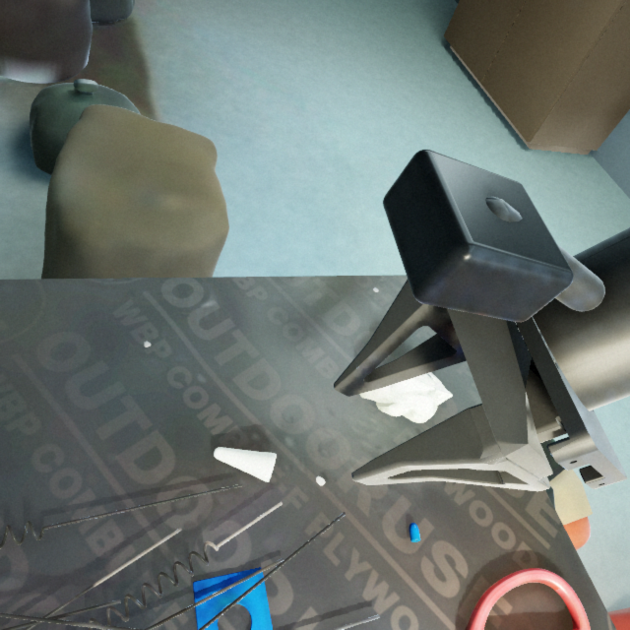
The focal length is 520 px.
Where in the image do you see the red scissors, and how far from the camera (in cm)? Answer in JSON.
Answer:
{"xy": [578, 613], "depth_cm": 28.1}

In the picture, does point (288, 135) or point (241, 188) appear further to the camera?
point (288, 135)

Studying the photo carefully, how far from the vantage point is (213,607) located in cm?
24.1

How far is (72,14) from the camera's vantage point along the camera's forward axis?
1649 millimetres

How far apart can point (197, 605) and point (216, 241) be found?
2.201ft

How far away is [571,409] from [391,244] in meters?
1.609

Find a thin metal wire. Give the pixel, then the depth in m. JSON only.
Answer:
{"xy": [120, 615], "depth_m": 0.223}

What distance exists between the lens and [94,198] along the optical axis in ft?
2.606

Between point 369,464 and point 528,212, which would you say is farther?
point 369,464

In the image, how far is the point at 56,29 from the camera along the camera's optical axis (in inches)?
64.44

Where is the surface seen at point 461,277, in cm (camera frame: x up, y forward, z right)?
(0.9, 12.9, 3.6)

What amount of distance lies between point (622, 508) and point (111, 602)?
1472 millimetres

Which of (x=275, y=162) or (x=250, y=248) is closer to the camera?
(x=250, y=248)

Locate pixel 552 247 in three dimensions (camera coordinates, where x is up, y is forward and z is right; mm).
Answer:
(18, 142, 65)

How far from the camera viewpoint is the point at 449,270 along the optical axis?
127 mm

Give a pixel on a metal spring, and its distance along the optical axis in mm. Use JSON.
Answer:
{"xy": [50, 526], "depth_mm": 240}

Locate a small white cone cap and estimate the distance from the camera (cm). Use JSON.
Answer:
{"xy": [247, 464], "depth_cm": 27.9}

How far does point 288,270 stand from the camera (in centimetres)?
153.8

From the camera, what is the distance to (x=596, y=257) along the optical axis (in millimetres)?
189

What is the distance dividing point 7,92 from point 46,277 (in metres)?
1.162

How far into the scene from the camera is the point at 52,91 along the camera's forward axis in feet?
4.826
